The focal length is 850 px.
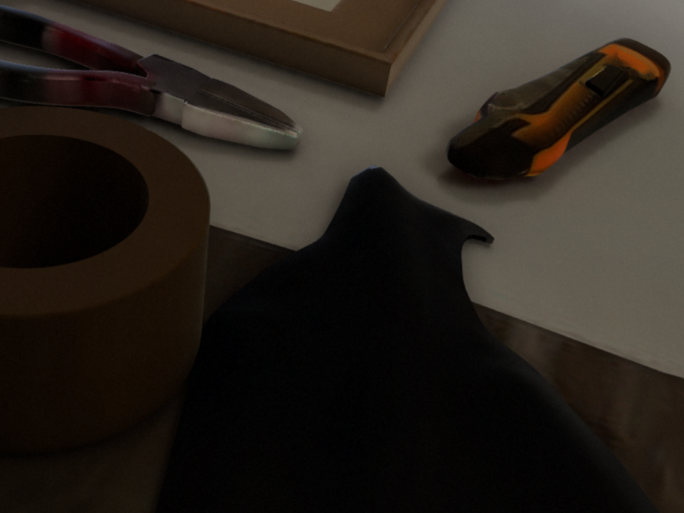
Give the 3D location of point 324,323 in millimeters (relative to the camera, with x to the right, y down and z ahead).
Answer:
(-5, 20, 253)

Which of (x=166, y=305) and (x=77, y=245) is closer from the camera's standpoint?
(x=166, y=305)

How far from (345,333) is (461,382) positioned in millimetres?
36

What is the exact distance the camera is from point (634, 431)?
250mm

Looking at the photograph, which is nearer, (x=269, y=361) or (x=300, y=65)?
(x=269, y=361)

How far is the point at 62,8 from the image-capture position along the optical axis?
39.1cm

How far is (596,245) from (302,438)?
0.151 meters

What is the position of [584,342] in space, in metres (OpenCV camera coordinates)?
(0.079, 0.028, 0.275)

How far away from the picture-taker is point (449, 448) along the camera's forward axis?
0.223 m

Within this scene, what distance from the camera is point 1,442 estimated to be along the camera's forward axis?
8.27 inches

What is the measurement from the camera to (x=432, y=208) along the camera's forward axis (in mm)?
308

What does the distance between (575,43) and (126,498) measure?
0.348 m

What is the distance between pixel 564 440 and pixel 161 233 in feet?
0.384

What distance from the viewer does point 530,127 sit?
13.06 inches

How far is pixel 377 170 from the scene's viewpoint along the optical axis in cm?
30.3

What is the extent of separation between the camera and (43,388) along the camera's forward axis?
20.0cm

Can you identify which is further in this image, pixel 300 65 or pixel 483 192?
pixel 300 65
